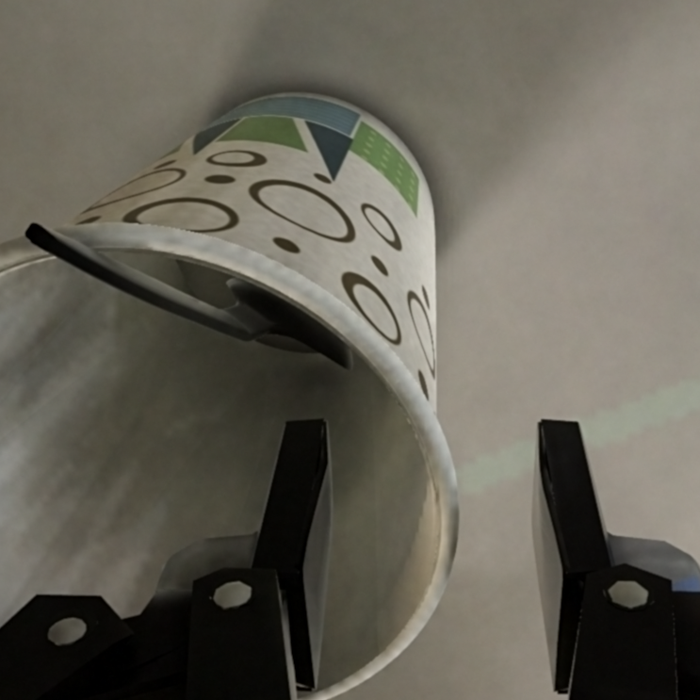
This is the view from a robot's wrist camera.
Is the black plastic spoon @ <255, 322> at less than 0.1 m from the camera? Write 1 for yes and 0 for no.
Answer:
0
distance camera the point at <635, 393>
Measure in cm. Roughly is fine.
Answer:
roughly 27 cm
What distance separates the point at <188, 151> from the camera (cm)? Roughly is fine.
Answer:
roughly 20 cm
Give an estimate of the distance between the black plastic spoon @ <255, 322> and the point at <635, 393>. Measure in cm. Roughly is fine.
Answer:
roughly 11 cm
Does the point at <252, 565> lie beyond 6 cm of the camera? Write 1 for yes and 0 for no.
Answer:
1
